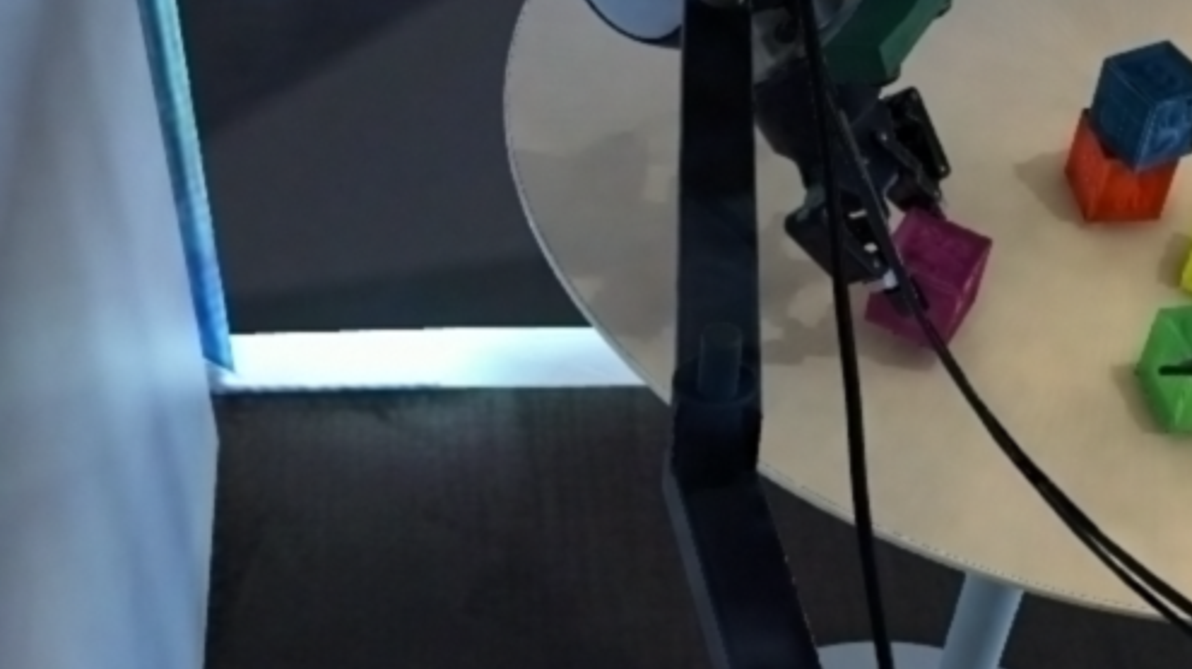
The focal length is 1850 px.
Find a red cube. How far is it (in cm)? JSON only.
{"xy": [1099, 174], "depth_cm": 122.3}
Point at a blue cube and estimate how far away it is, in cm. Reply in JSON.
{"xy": [1128, 107], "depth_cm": 119.0}
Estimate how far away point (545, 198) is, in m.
1.214
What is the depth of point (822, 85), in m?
0.544
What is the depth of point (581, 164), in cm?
123.9
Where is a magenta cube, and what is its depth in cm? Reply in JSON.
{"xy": [942, 261], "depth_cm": 111.2}
